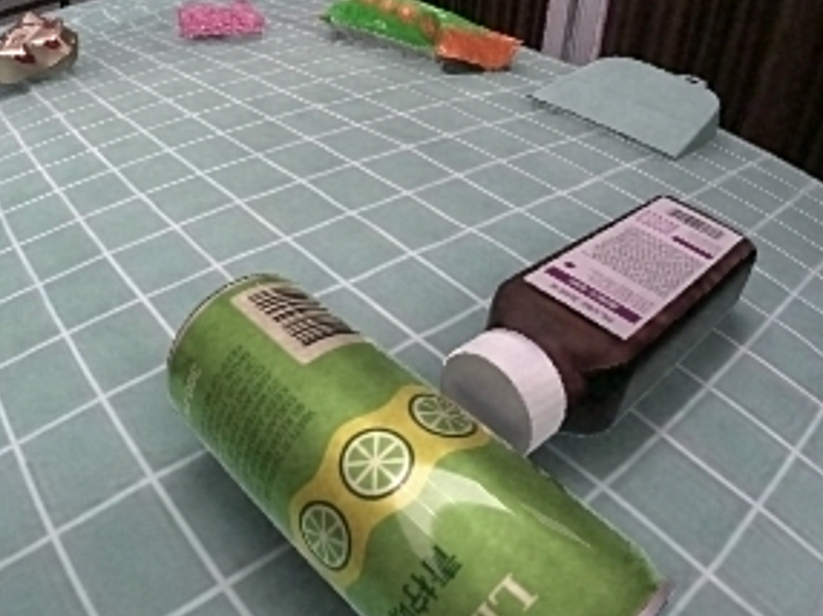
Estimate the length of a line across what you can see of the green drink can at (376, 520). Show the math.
True size: about 5.2 cm
Endpoints: (325, 579), (469, 414)
Size in pixels = sqrt((469 - 325)^2 + (579 - 414)^2) = 219 px
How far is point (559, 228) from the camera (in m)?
0.320
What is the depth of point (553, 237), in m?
0.313
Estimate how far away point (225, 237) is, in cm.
30.3
